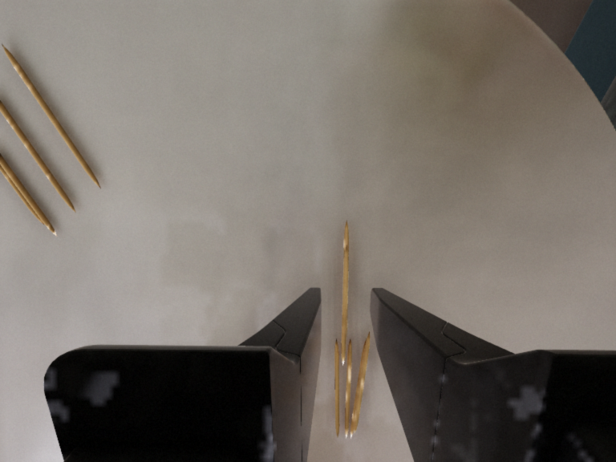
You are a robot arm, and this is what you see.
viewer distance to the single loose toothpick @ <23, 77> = 115 millimeters
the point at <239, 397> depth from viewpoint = 37 millimeters
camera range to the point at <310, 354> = 72 millimeters
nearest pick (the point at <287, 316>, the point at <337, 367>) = The point at <287, 316>
